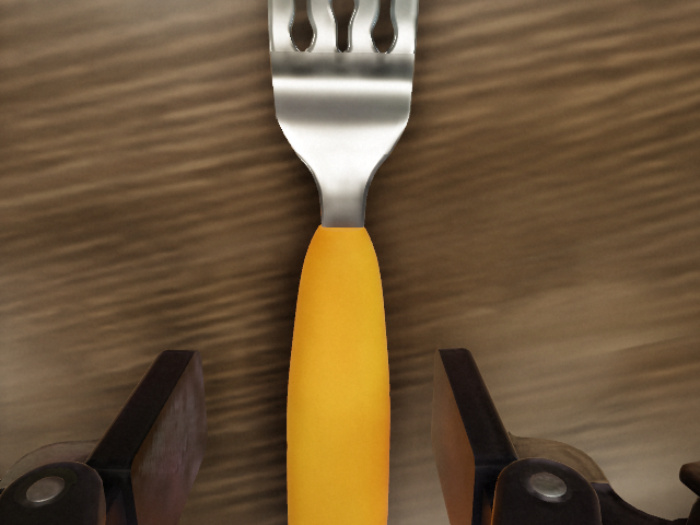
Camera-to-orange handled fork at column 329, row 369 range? 11.2 cm
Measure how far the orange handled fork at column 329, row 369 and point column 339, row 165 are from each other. 3.7 cm
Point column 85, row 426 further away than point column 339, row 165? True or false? true
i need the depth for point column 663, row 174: 12.0 cm
